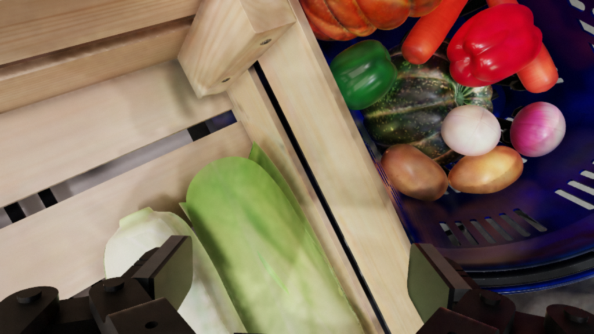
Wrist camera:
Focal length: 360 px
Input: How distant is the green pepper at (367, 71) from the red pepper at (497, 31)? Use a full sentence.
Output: The green pepper at (367, 71) lies at a distance from the red pepper at (497, 31) of about 137 millimetres.
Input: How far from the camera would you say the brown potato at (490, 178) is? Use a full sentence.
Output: The distance from the camera to the brown potato at (490, 178) is 413 millimetres.
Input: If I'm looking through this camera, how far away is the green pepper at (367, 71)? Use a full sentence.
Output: The range from the camera to the green pepper at (367, 71) is 407 millimetres.
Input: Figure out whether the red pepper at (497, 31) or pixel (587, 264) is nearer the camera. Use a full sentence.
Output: Looking at pixel (587, 264) and the red pepper at (497, 31), what sits nearer the lens is pixel (587, 264).
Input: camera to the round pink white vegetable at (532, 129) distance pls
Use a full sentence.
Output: The round pink white vegetable at (532, 129) is at a depth of 411 millimetres.
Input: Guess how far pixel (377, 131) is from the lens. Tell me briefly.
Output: Along the camera's viewing axis, pixel (377, 131) is 478 millimetres out.
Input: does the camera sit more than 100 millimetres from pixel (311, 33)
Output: Yep.
